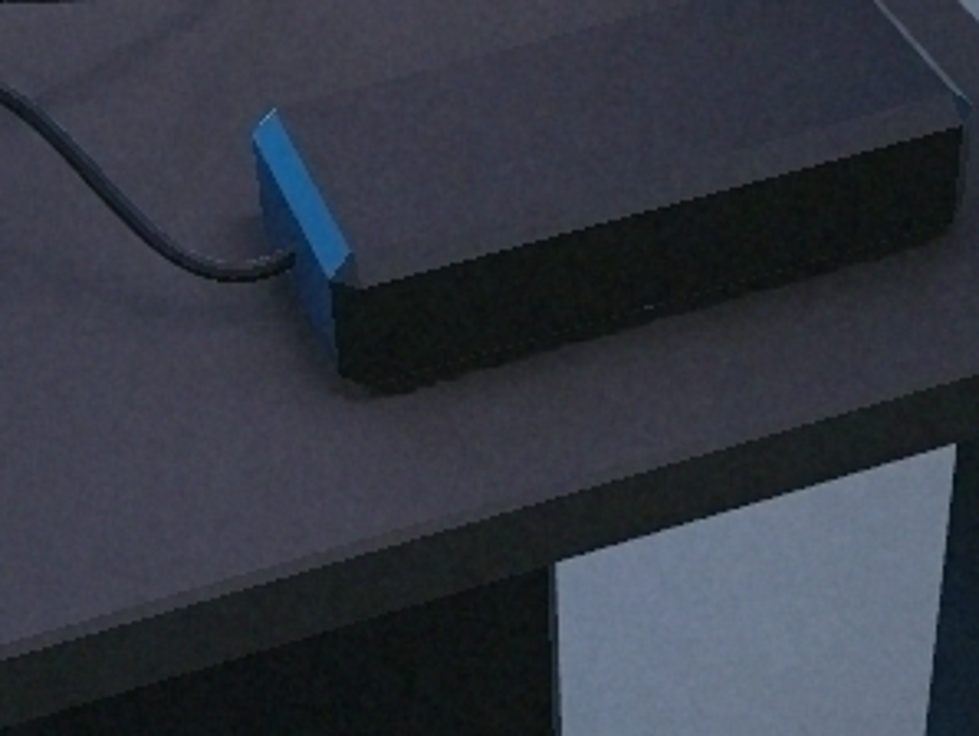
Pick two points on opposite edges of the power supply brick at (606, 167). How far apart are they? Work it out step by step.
True size ≈ 14.0 cm
Edges: (295, 254), (945, 74)
Size in the image = sqrt((945 - 295)^2 + (254 - 74)^2) = 674 px
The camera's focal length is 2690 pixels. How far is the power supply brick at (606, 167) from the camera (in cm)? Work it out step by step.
Distance = focal length * true size / size in the image = 2690 * 14.0 / 674 = 55.9 cm
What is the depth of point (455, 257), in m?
0.527
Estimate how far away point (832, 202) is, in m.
0.550
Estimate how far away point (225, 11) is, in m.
0.649
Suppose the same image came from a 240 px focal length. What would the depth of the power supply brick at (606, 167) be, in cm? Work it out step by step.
Distance = focal length * true size / size in the image = 240 * 14.0 / 674 = 5.0 cm
